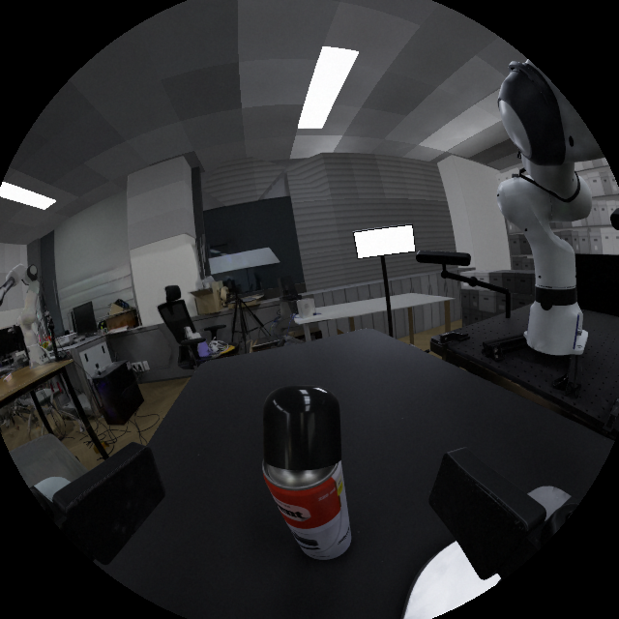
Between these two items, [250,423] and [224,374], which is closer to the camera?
[250,423]

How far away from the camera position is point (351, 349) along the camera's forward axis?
27.96 inches

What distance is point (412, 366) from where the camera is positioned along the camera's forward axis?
1.679ft

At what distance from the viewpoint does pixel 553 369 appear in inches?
10.75

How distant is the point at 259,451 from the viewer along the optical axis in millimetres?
311

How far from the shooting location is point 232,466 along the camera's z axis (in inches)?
10.86

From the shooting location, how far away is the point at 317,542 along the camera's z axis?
0.372 ft

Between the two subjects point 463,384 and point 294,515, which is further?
point 463,384

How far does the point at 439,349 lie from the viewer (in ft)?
1.96

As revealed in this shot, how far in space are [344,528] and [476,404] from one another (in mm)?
316

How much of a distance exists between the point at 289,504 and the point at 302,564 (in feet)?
0.41

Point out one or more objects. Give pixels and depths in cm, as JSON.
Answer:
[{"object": "black can lid", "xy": [315, 440], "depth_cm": 11.5}]

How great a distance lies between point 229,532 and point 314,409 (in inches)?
8.60

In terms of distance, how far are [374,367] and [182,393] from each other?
0.53 m

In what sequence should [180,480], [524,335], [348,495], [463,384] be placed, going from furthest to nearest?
[524,335], [463,384], [180,480], [348,495]

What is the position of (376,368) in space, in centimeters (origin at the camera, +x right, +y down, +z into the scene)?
(16.9, 14.7, 54.7)

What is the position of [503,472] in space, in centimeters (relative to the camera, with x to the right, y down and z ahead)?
(23.6, 19.8, 15.5)

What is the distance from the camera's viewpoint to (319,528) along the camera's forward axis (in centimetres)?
10.9
